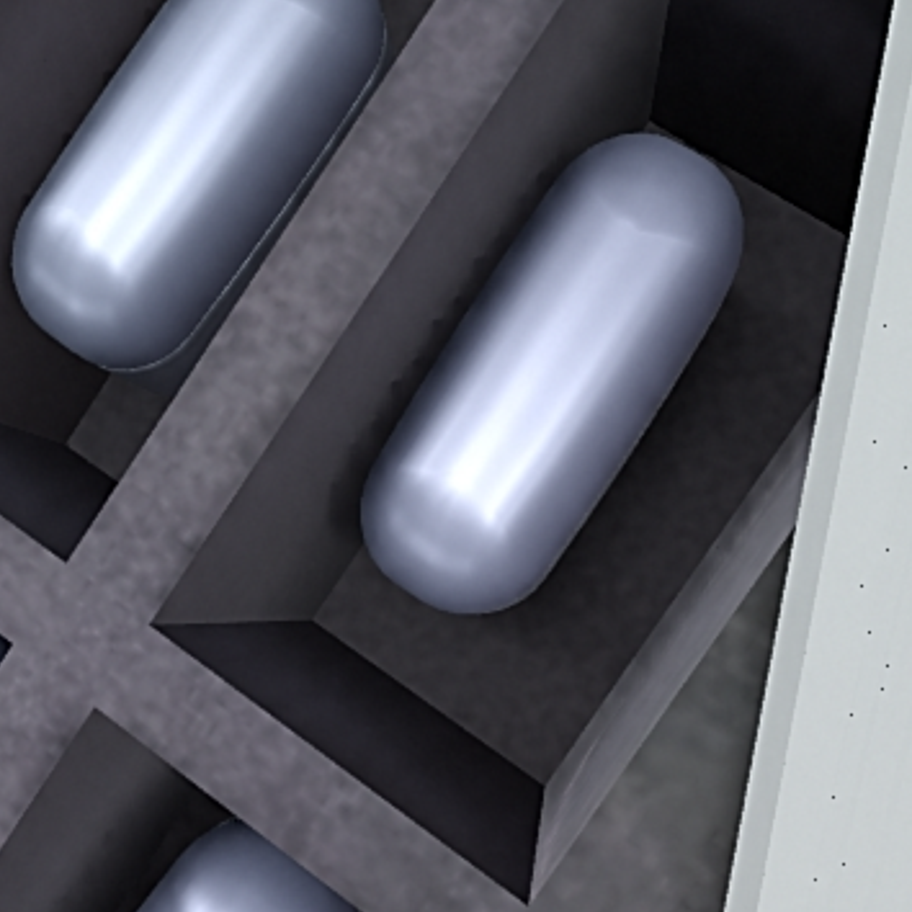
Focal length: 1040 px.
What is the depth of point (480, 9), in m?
0.094
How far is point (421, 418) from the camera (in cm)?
11.2
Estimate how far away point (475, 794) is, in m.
0.117
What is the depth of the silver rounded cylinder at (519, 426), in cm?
10.9
